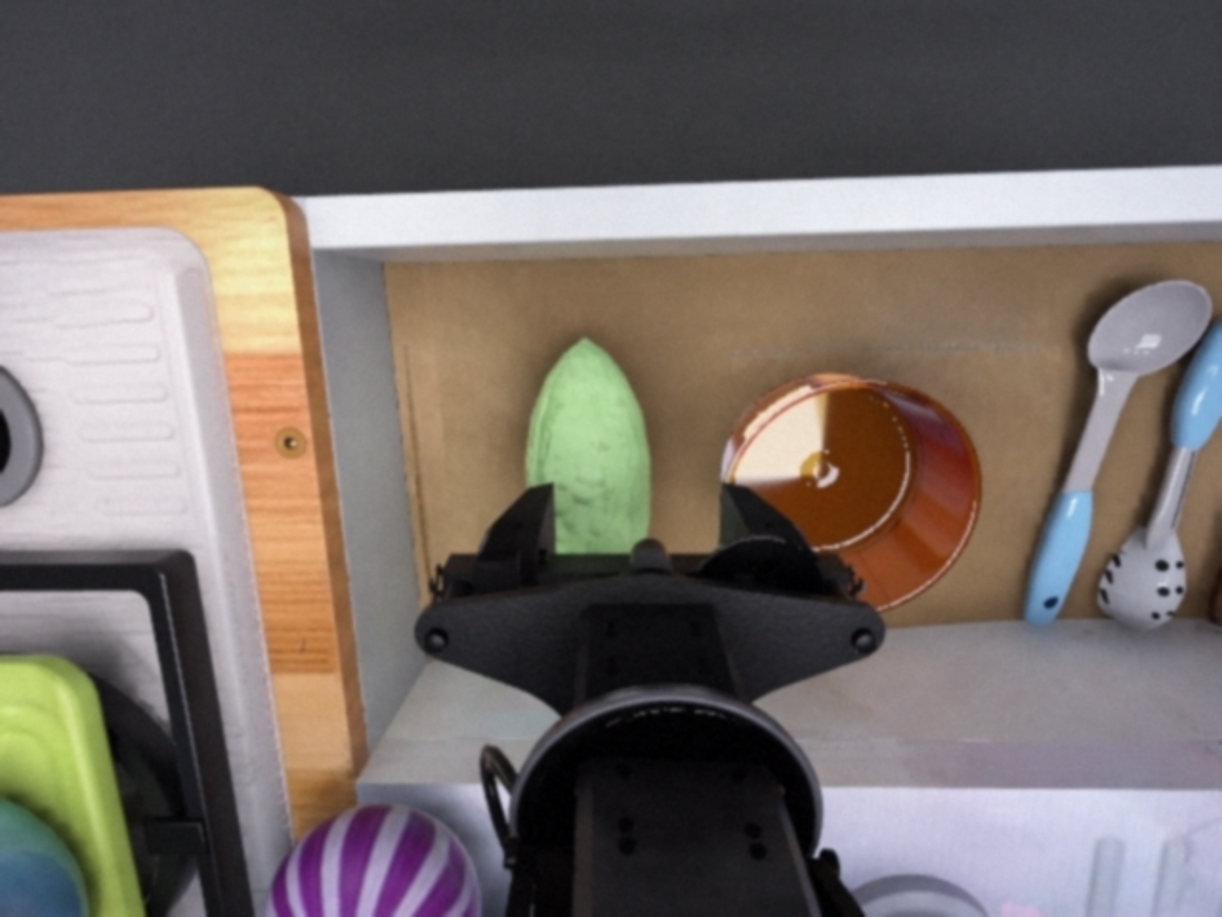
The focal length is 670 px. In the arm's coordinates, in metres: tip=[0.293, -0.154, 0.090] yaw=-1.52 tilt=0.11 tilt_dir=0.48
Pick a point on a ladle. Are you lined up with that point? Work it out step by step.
Ladle: pixel (1131, 337)
Going straight down, the gripper lands at: (637, 500)
Error right in the image ≈ 0.178 m
Error up in the image ≈ 0.054 m
Image right, in the arm's axes = (cos(yaw), sin(yaw)) = (cos(-1.52), sin(-1.52)) = (0.051, -0.999)
Image up, in the arm's axes = (-sin(yaw), cos(yaw)) = (0.999, 0.051)
Move = error right × image right + error up × image up = 0.178 × (0.051, -0.999) + 0.054 × (0.999, 0.051) = (0.063, -0.175) m
Target = tip + move = (0.293, -0.154) + (0.063, -0.175) = (0.356, -0.329) m
Length of the move = √(0.063² + (-0.175)²) = 0.186 m
Lined up (within 0.02 m)? 0.186 ≥ 0.02, so no
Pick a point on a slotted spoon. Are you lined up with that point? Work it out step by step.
Slotted spoon: pixel (1146, 604)
Going straight down, the gripper lands at: (637, 500)
Error right in the image ≈ 0.204 m
Error up in the image ≈ -0.051 m
Image right, in the arm's axes = (cos(yaw), sin(yaw)) = (cos(-1.52), sin(-1.52)) = (0.051, -0.999)
Image up, in the arm's axes = (-sin(yaw), cos(yaw)) = (0.999, 0.051)
Move = error right × image right + error up × image up = 0.204 × (0.051, -0.999) + (-0.051) × (0.999, 0.051) = (-0.041, -0.206) m
Target = tip + move = (0.293, -0.154) + (-0.041, -0.206) = (0.252, -0.360) m
Length of the move = √((-0.041)² + (-0.206)²) = 0.210 m
Lined up (within 0.02 m)? 0.210 ≥ 0.02, so no
